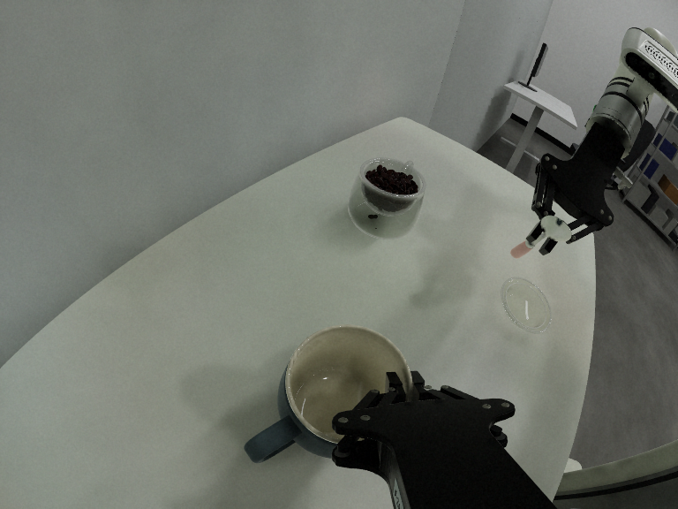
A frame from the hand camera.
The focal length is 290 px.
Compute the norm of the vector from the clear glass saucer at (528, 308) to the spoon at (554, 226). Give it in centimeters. Roughly 23.8 cm in a straight line.
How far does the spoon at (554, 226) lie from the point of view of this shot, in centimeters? Estimated at 17.6 cm.
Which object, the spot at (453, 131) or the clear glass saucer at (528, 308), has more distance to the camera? Looks like the spot at (453, 131).
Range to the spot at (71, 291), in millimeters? Maybe 277 mm.
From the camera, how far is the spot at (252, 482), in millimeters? Approximately 197 mm.
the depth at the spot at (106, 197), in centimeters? 27.1 cm.
